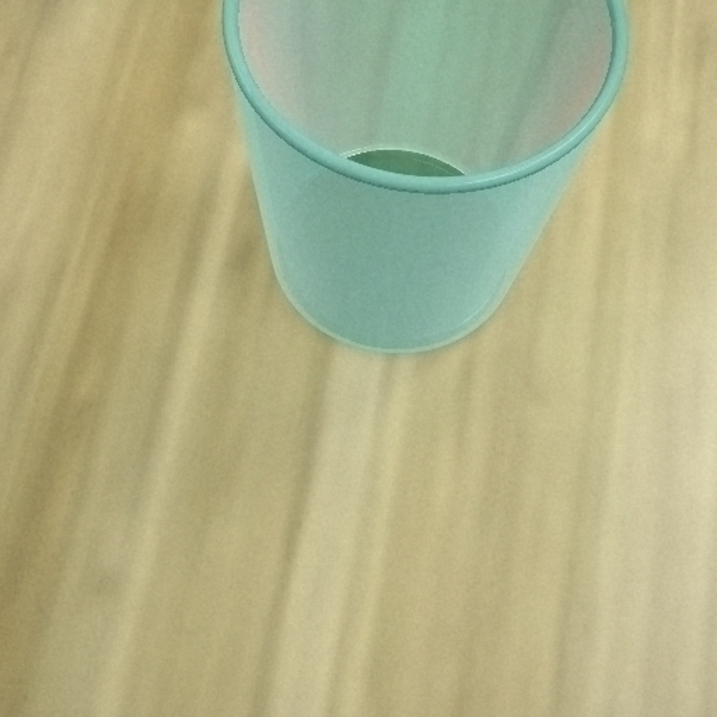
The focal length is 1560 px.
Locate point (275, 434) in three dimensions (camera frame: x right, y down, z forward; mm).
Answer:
(-18, 17, 339)

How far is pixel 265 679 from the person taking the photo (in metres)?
0.32

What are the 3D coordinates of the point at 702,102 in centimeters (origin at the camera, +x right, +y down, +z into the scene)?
(8.5, -6.3, 38.6)

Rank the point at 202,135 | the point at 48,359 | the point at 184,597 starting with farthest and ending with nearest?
the point at 202,135 → the point at 48,359 → the point at 184,597

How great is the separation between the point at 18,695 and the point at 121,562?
1.33 inches

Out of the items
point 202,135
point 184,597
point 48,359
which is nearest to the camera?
point 184,597

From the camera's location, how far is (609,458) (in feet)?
1.12

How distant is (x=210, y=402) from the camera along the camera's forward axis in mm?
342

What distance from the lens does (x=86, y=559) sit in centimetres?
32.4

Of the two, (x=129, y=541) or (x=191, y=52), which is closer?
(x=129, y=541)

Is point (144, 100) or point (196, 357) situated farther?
point (144, 100)

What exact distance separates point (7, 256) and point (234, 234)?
52 millimetres

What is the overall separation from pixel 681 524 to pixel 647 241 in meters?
0.07

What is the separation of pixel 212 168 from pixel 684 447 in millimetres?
127

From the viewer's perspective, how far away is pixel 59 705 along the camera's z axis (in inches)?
12.22

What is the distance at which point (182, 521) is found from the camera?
0.33 m

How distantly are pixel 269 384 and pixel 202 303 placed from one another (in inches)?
1.00

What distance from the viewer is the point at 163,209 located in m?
0.36

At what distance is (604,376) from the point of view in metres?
0.35

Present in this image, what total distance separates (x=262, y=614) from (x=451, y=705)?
0.141ft

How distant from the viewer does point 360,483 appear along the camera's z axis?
33.5 centimetres

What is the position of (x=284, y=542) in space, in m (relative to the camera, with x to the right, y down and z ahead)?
(-0.016, 0.039, 0.328)

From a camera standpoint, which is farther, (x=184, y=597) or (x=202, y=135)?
(x=202, y=135)
